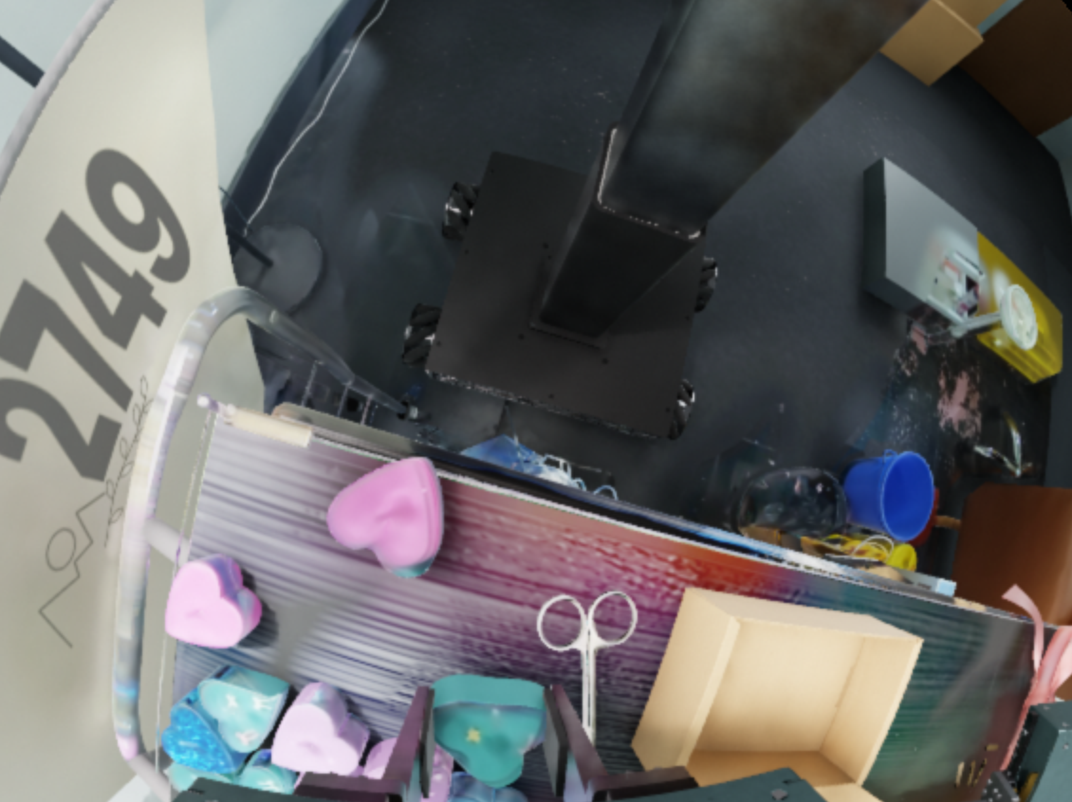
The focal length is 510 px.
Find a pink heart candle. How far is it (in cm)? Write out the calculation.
Location: (378, 516)
Opposite edges: (371, 549), (426, 456)
Size in pixels = sqrt((426 - 371)^2 + (549 - 456)^2) = 108 px
Real size ≈ 4.2 cm
Depth = focal length * real size / size in pixels = 510 * 4.2 / 108 = 19.8 cm
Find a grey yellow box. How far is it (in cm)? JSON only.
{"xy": [904, 270], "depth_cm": 118.4}
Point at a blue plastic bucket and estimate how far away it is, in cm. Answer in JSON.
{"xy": [898, 497], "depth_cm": 122.0}
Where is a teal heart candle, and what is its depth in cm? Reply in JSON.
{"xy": [480, 740], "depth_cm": 16.7}
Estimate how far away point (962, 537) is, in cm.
103.2
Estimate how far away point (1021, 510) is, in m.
0.82
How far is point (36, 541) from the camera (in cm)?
20.9
